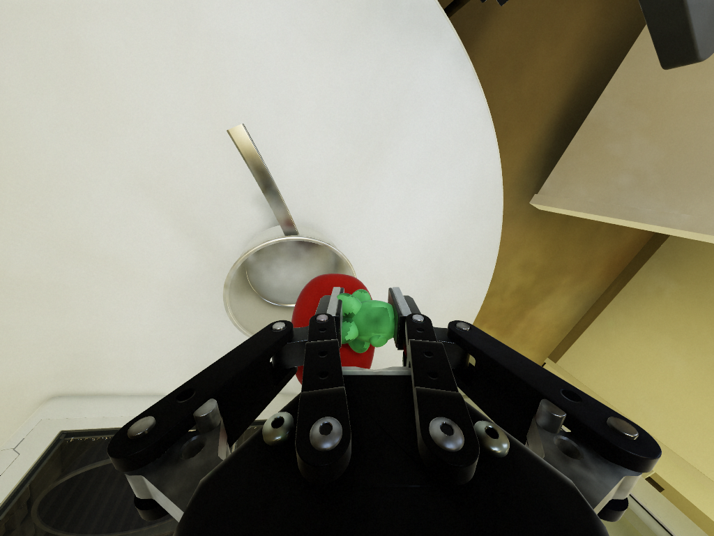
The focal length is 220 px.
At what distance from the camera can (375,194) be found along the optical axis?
30.2 cm

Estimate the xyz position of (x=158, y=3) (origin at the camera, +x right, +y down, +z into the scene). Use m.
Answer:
(-0.164, -0.219, 0.178)

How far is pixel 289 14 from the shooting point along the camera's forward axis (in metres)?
0.203

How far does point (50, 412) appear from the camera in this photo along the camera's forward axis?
0.271m

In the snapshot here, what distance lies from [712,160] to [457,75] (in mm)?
1370

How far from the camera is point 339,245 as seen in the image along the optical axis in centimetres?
31.9

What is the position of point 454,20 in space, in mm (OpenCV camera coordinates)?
(381, -968, 842)

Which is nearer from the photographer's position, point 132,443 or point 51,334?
point 132,443

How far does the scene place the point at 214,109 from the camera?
0.216 m

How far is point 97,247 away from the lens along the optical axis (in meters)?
0.234

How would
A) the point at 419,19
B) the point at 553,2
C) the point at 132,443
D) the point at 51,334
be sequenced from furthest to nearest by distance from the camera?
the point at 553,2
the point at 51,334
the point at 419,19
the point at 132,443

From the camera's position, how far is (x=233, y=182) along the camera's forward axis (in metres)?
0.246

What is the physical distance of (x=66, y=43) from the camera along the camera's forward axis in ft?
0.568

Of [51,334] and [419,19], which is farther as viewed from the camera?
[51,334]

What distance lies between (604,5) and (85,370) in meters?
2.117

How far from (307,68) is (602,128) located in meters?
1.720

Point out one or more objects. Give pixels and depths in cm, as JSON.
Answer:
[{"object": "steel saucepan", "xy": [255, 285], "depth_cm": 30.3}]

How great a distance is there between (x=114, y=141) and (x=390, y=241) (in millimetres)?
325
